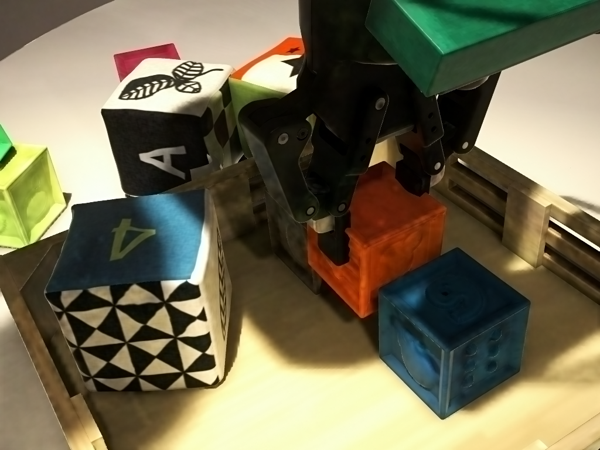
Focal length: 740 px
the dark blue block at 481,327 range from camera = 0.353 m.
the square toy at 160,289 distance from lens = 0.360 m.
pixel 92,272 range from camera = 0.366 m.
